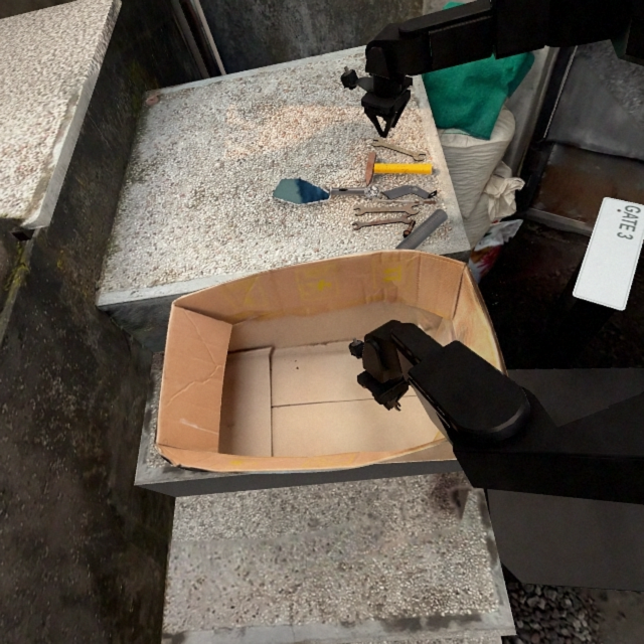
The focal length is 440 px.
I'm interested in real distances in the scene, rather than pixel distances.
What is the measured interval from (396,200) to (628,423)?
64.2 cm

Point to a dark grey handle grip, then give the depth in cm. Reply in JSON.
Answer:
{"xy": [442, 216], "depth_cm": 85.3}

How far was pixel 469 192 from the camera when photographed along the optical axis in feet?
4.60

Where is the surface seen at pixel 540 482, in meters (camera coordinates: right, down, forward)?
(0.214, 0.157, 0.428)

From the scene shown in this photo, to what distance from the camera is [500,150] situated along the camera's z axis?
135.6cm

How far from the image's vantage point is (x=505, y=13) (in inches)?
27.06

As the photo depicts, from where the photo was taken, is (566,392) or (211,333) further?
(566,392)

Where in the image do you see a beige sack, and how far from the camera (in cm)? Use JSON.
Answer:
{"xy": [491, 206], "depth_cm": 144.3}

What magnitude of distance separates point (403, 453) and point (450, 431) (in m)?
0.18

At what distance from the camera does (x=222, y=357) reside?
87.5 centimetres

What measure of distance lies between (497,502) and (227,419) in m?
0.82

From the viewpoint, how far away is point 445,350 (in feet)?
1.85

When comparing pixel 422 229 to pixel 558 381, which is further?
pixel 558 381

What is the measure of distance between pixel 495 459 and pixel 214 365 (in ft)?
1.87

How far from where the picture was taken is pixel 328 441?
0.93m

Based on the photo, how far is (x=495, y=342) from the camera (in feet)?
2.25

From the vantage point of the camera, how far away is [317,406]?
97.3 centimetres

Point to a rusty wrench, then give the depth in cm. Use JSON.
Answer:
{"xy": [363, 209], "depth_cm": 91.9}

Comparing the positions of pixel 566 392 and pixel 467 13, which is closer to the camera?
pixel 467 13

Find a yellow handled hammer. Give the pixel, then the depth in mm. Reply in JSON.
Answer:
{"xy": [419, 168], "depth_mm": 934}

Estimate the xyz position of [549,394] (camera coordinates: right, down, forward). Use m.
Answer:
(0.713, 0.228, 1.367)
